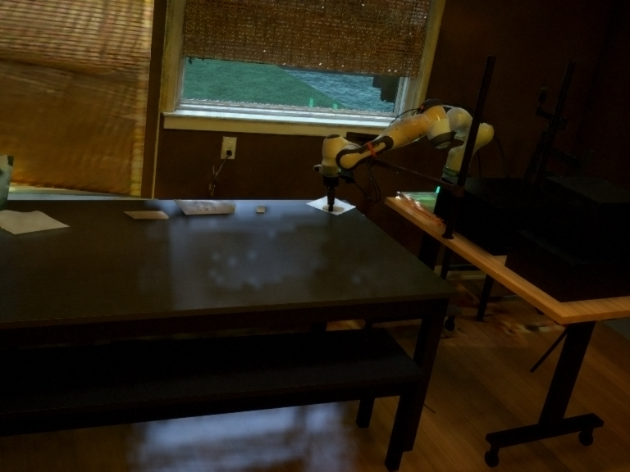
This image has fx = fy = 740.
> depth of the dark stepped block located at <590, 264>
It's about 2.69m away.
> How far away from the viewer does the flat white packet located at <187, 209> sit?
It's 3.05m away.
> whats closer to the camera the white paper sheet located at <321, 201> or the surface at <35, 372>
It's the surface at <35, 372>.
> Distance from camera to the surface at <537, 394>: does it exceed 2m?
yes
